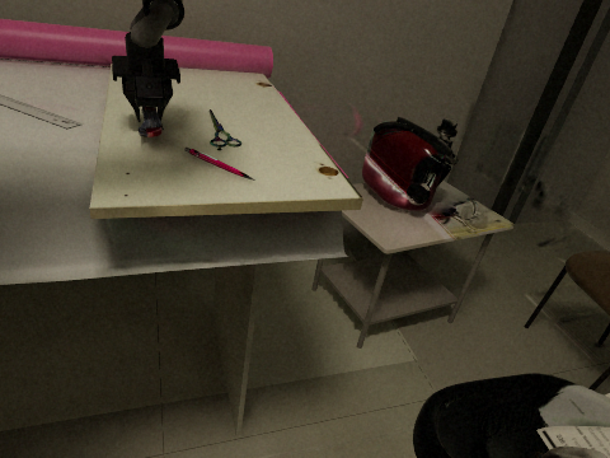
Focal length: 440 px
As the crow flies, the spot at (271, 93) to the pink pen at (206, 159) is 17 inches.
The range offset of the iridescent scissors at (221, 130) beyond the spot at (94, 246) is 6 inches.
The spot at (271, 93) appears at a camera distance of 42 inches.
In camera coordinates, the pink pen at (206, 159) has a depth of 28 inches.
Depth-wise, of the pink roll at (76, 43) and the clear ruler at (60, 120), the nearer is the clear ruler.
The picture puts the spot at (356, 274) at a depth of 70 inches.
